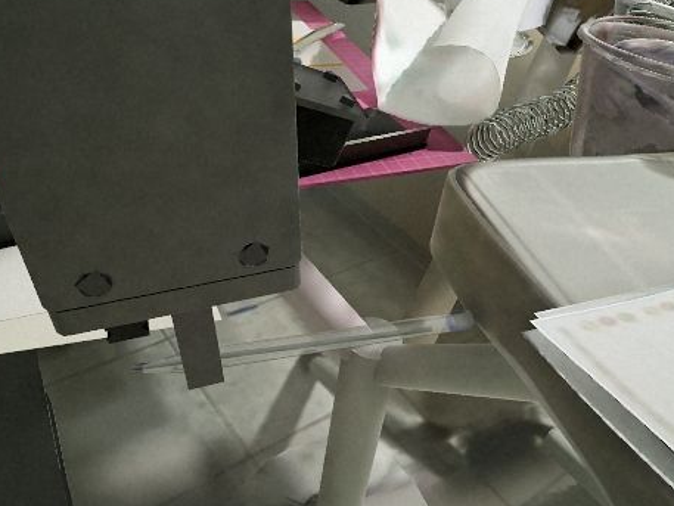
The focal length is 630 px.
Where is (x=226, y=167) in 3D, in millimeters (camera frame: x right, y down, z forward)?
(-17, -13, 95)

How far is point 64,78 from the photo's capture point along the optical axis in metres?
0.080

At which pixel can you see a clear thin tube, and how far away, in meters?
(435, 323), 0.254 meters

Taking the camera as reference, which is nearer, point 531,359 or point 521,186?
point 531,359

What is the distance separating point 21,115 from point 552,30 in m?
0.595

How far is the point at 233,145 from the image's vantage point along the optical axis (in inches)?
3.66

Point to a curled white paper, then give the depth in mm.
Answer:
[441,68], 474 mm

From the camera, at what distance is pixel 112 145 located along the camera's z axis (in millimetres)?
88

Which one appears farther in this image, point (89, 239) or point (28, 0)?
point (89, 239)

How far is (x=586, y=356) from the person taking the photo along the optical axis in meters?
0.187

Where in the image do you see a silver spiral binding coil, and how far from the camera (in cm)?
(567, 86), 42.0 cm

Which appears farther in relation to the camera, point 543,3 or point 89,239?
point 543,3

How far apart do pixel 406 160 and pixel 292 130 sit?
0.277 m

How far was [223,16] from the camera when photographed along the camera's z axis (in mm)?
81

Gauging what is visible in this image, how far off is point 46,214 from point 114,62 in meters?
0.025

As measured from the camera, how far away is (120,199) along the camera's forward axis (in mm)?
93

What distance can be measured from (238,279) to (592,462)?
0.160 m

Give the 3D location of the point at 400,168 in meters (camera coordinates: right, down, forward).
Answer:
(0.036, -0.048, 0.356)

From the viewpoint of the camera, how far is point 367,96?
1.406 ft

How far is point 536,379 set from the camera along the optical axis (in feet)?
0.770
